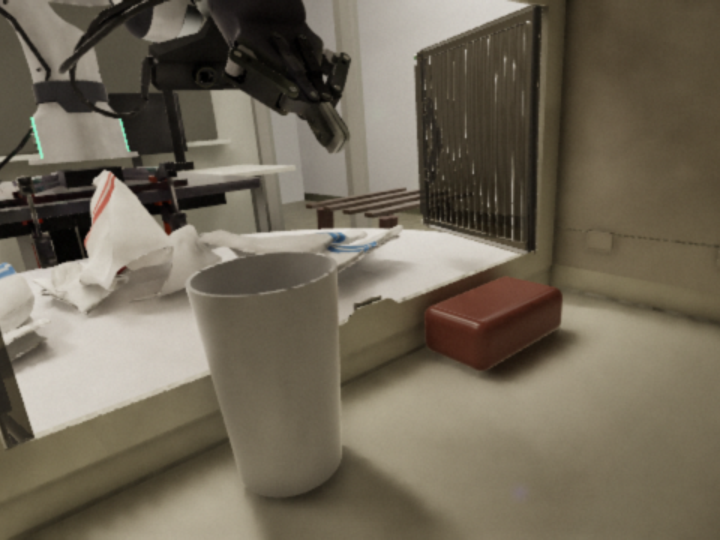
Distance of the cup @ (245,326) from camera < 0.1 m? Reply YES or NO.
NO
I need the actual distance from the red rectangular block @ (504,327) to pixel (653,152), not the on-screen one. Round it. Tell me briefly.
Roughly 0.19 m in a straight line.
Compared to the red rectangular block @ (504,327), how much farther from the lens is the white towel @ (131,243)? Round it. Tell me briefly.
It's 0.16 m deeper.
